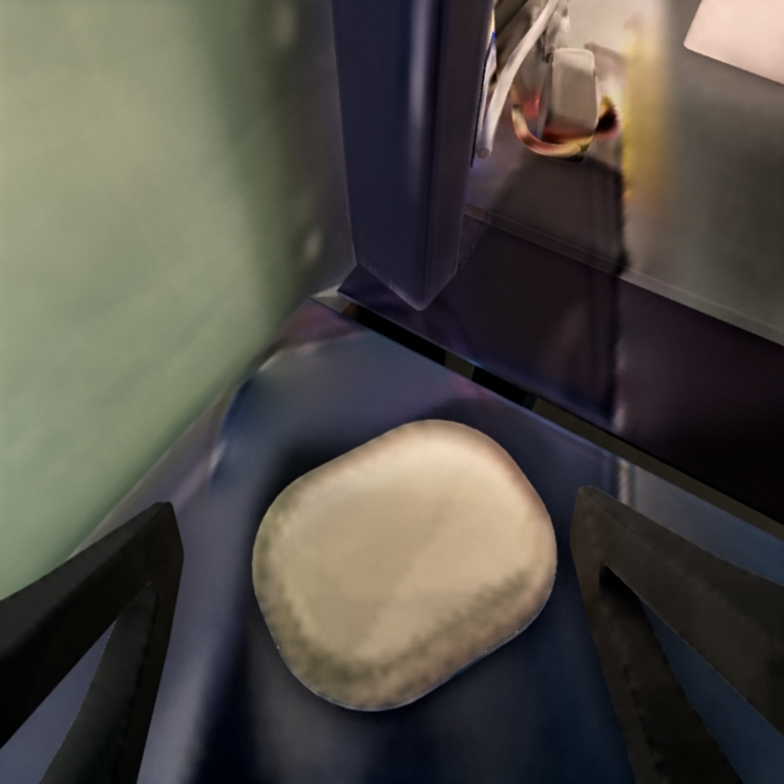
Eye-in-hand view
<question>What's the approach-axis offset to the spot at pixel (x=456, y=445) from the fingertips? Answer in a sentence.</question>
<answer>Projected onto the approach axis, the distance from the fingertips to the spot at pixel (x=456, y=445) comes to 14 millimeters.</answer>
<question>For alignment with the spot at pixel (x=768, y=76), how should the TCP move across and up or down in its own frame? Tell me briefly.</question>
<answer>Move 150 millimeters right and 69 millimeters up.</answer>
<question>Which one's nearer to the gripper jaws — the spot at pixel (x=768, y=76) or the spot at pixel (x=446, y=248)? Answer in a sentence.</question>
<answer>Of the spot at pixel (x=768, y=76) and the spot at pixel (x=446, y=248), the one closer to the gripper's fingertips is the spot at pixel (x=446, y=248).</answer>
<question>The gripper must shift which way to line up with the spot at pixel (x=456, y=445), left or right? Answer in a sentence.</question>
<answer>From the hand's current position, the spot at pixel (x=456, y=445) is to the right.</answer>
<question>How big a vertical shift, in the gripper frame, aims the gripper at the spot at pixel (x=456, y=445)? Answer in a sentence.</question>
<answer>Aligning the fingers with the spot at pixel (x=456, y=445), as seen in the wrist camera, takes a vertical move of 7 millimeters up.</answer>
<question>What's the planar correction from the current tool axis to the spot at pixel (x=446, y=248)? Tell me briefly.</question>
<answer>Go 21 millimeters right and 30 millimeters up.</answer>
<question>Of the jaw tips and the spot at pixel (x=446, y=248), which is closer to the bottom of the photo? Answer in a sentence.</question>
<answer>The jaw tips are nearer the bottom of the photo than the spot at pixel (x=446, y=248).</answer>
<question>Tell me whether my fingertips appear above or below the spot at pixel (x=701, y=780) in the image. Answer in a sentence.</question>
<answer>In the image, the fingertips are above the spot at pixel (x=701, y=780).</answer>
